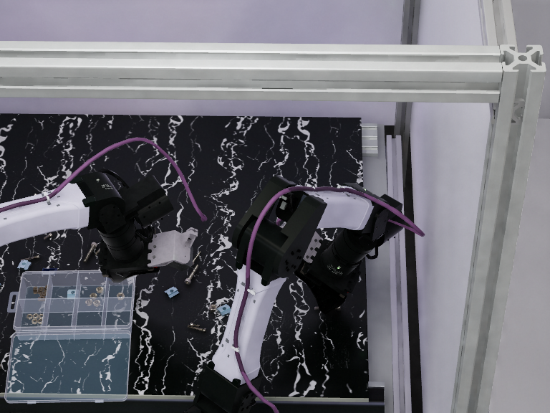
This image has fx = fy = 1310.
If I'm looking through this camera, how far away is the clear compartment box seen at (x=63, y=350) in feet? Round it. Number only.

7

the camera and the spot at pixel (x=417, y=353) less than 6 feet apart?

nope

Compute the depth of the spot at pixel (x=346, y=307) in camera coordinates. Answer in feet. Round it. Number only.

8

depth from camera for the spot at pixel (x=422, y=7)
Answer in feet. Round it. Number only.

8

